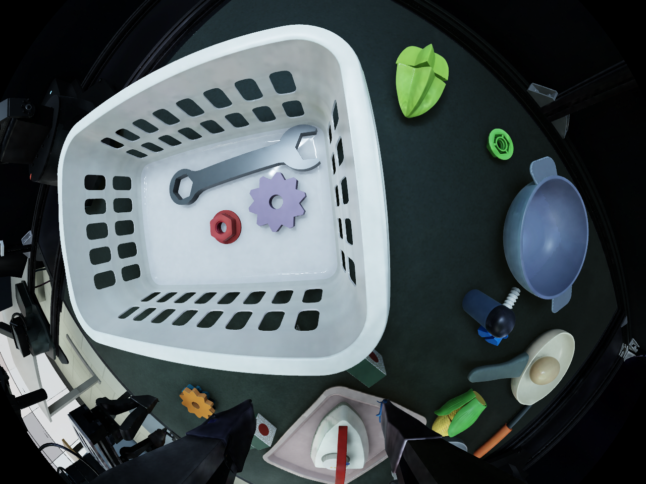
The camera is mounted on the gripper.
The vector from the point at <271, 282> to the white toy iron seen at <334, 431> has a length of 7 in.
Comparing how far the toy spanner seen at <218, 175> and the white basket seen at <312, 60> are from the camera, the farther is the toy spanner.
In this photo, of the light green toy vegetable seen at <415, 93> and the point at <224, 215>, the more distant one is the point at <224, 215>.
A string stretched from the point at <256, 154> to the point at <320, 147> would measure 2 in.
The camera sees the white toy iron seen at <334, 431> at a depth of 9 in.
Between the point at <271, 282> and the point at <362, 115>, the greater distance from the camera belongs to the point at <271, 282>.
